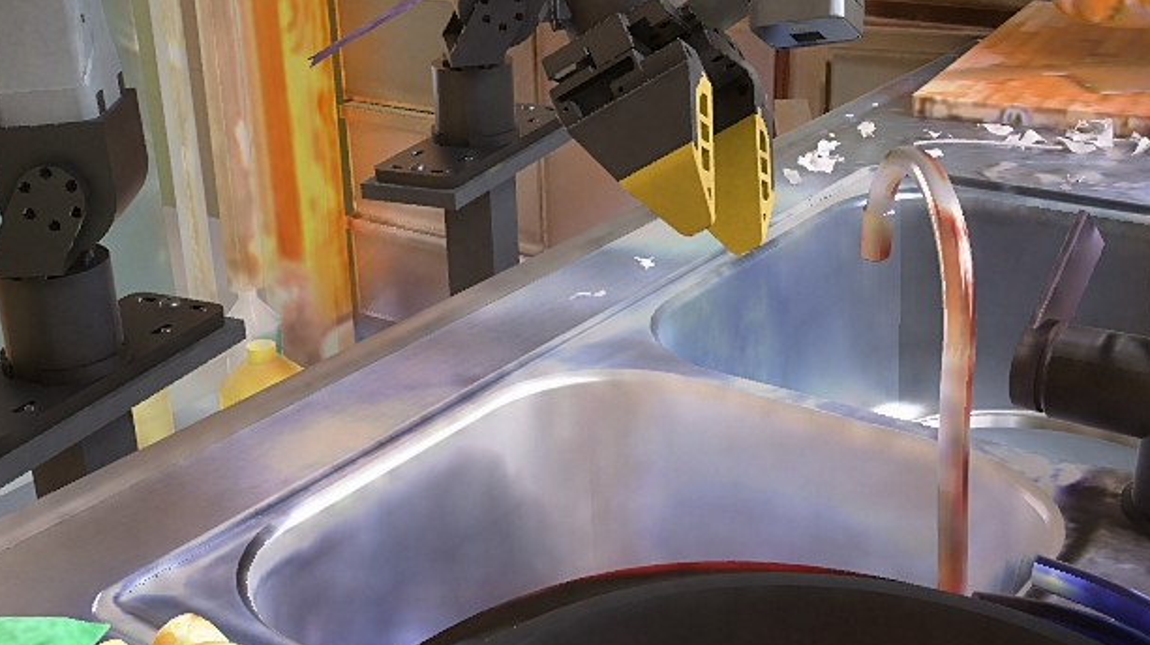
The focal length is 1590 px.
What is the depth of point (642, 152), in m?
0.66
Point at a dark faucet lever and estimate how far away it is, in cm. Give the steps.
Pixel: (1040, 338)
Edge pixels: (1018, 407), (1089, 215)
Size in pixels = √((1089 - 1018)² + (407 - 215)²) = 205 px
True size ≈ 9.1 cm
Depth = focal length × true size / size in pixels = 1590 × 9.1 / 205 = 70.6 cm
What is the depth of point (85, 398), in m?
0.83
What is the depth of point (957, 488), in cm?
47.8
